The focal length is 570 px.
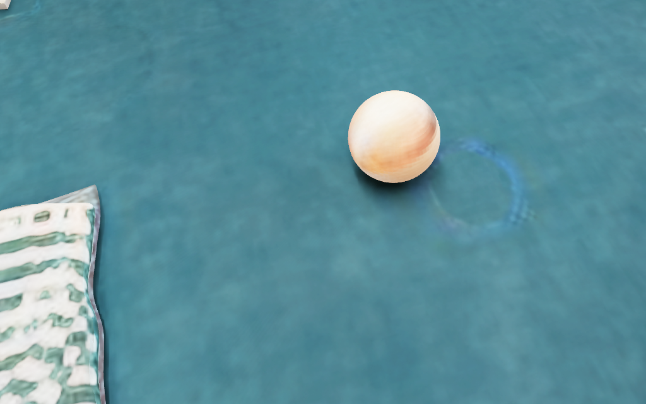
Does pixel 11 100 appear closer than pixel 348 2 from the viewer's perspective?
Yes

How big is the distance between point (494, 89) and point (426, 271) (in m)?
0.176

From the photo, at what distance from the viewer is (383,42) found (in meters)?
0.500

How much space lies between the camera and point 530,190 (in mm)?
411

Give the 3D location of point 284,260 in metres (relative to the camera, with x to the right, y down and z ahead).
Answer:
(-0.026, 0.040, 0.390)

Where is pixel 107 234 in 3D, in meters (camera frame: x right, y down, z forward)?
(-0.154, 0.023, 0.408)

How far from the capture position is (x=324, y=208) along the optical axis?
411mm

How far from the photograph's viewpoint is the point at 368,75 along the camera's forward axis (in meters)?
0.480

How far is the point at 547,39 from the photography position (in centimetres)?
49.3

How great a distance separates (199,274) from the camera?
0.388 meters

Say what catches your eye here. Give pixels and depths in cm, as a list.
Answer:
- cream-orange ball (376, 137): 37.4 cm

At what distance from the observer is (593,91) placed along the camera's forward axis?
1.506 feet

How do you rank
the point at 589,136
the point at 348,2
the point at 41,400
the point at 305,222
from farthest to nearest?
1. the point at 348,2
2. the point at 589,136
3. the point at 305,222
4. the point at 41,400

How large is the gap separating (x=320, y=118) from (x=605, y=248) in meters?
0.227

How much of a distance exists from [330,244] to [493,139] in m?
0.153

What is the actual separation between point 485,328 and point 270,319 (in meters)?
0.136

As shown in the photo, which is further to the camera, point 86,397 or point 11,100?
point 11,100

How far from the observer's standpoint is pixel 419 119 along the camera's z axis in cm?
37.4
